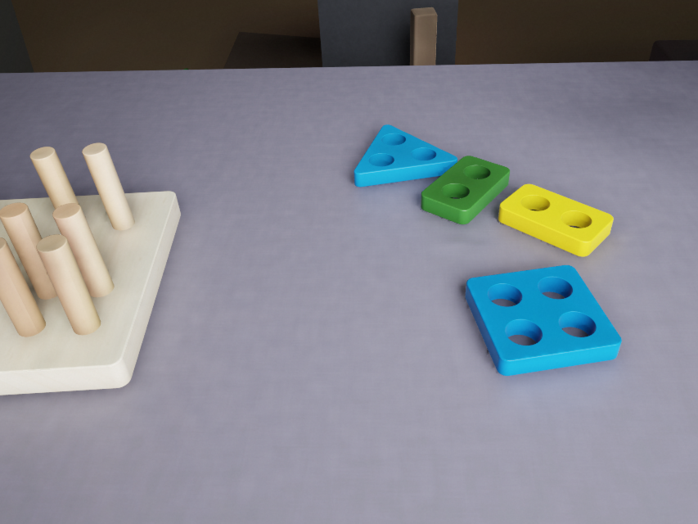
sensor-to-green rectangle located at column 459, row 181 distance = 0.30 m
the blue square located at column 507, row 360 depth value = 0.22 m
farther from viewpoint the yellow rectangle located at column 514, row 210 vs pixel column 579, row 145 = pixel column 579, row 145
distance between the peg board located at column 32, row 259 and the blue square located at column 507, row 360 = 0.17 m
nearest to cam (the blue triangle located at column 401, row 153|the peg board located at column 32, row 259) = the peg board
